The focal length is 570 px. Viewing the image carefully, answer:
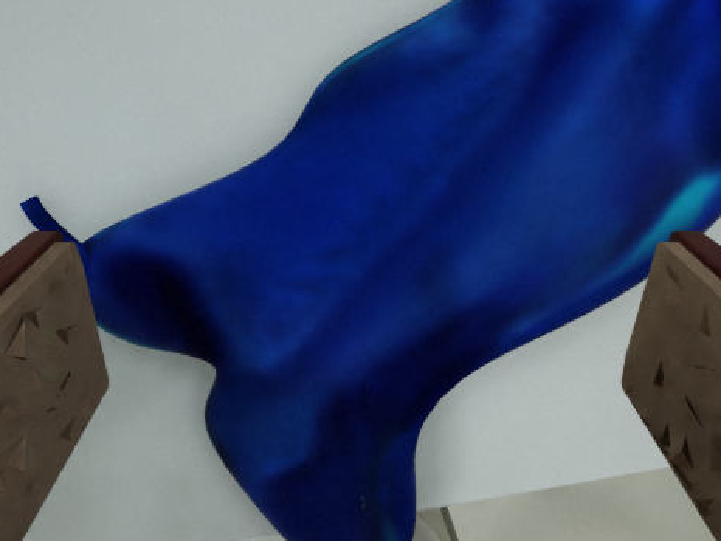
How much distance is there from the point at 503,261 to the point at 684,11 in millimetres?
75

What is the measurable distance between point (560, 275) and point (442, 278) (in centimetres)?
2.9

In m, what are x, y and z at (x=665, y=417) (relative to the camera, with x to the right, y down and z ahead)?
(0.035, 0.017, 0.068)

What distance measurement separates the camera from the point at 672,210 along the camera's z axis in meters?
0.14

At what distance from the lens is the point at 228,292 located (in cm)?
14.3

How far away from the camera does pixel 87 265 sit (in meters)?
0.15

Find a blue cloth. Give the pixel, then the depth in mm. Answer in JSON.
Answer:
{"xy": [340, 272], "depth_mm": 145}

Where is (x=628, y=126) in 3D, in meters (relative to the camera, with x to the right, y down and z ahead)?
(0.064, -0.035, 0.135)

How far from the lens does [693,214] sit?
13.6 cm

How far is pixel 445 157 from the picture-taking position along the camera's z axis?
0.15m

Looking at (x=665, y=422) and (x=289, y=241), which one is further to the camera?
(x=289, y=241)

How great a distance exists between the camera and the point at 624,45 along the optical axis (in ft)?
0.44

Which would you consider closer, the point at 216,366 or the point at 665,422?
the point at 665,422

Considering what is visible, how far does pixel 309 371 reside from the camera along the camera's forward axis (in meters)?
0.15

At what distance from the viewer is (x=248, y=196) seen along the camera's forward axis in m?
0.14

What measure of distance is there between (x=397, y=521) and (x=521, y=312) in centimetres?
6.2
